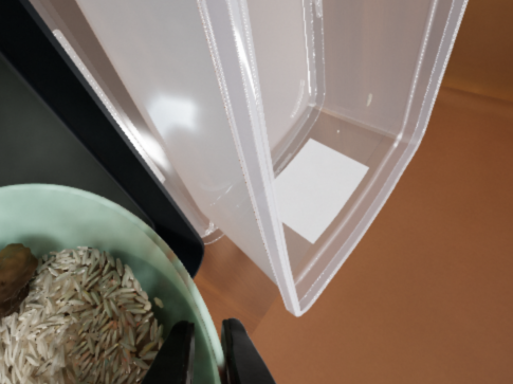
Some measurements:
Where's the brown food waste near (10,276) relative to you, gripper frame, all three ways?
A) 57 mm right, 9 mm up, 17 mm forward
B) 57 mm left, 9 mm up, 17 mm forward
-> B)
